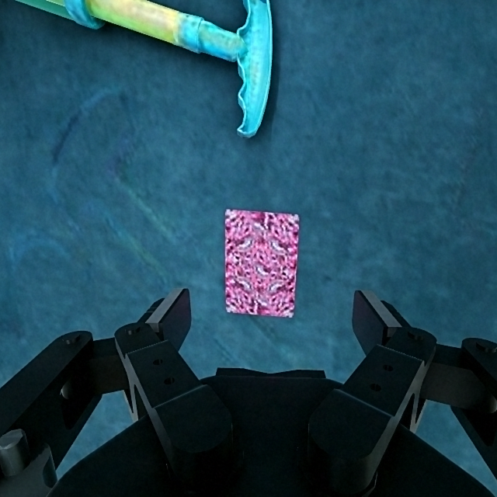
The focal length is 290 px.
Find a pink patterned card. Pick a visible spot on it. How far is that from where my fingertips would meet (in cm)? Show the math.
Where the fingertips would meet: pixel (270, 303), depth ≈ 15.1 cm
Pink patterned card: pixel (267, 293), depth ≈ 24.3 cm
Forward = object depth - fingertip depth = 24.3 - 15.1 = 9.2 cm
Right of the fingertips ≈ 0.3 cm
Down from the fingertips ≈ 0.9 cm
Total distance = sqrt(forward^2 + right^2 + down^2) = sqrt(9.2^2 + 0.3^2 + 0.9^2) = 9.2 cm
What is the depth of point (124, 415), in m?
0.284
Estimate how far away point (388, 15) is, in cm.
19.0
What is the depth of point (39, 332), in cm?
26.4
